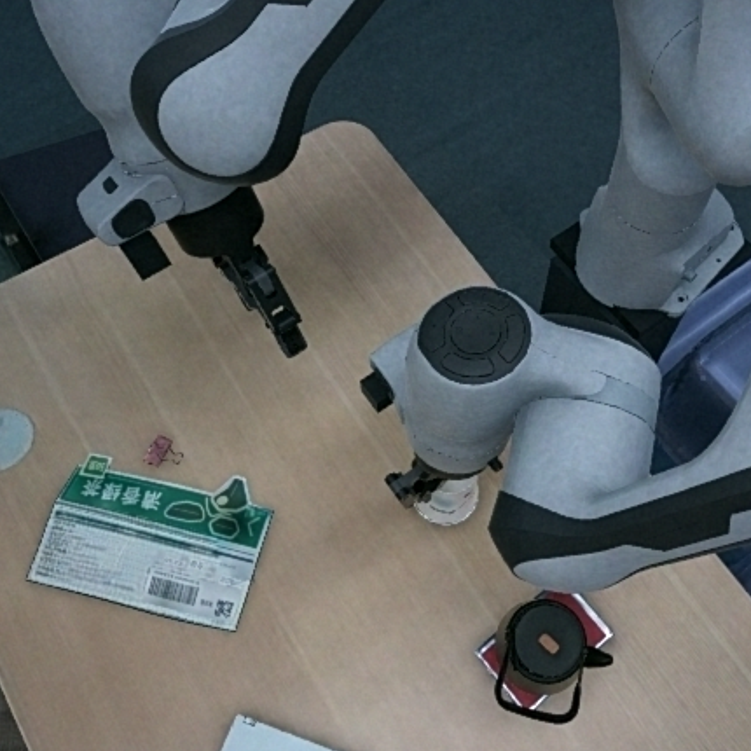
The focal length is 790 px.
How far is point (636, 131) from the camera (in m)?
0.778
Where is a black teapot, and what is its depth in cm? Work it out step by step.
Location: (517, 668)
Edge pixels: (509, 710), (575, 613)
Size in pixels = √((575 - 509)² + (710 - 613)²) = 117 px
Physical size ≈ 11.3 cm
Depth = focal length × physical size / size in pixels = 790 × 11.3 / 117 = 76.3 cm
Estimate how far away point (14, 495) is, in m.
0.885
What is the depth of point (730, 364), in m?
0.930
